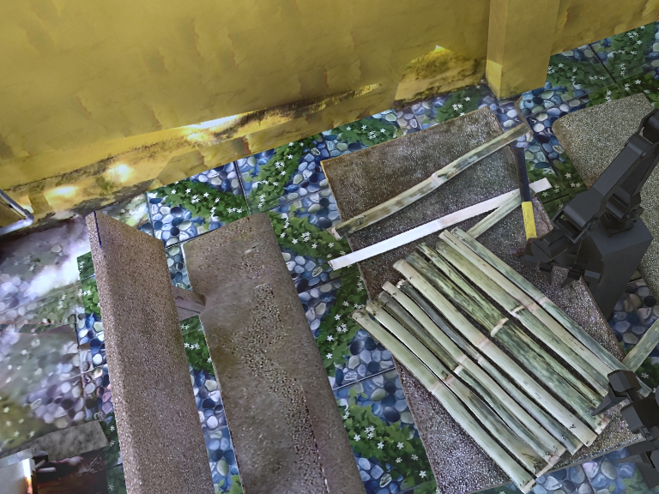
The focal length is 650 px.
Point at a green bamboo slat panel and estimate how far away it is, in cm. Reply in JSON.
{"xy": [443, 346], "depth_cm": 159.7}
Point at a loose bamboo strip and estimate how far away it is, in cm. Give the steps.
Position in the image: (396, 201)
Edge pixels: (333, 237), (529, 130)
Span in the image = sqrt((529 - 333)**2 + (237 - 130)**2) = 223 px
Physical span ~ 63.9 cm
Distance from the camera = focal length * physical span / span in the image = 650 * 63.9 / 223 = 186.3 cm
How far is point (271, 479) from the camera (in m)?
1.780
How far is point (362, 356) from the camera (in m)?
2.271
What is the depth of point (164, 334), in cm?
183.0
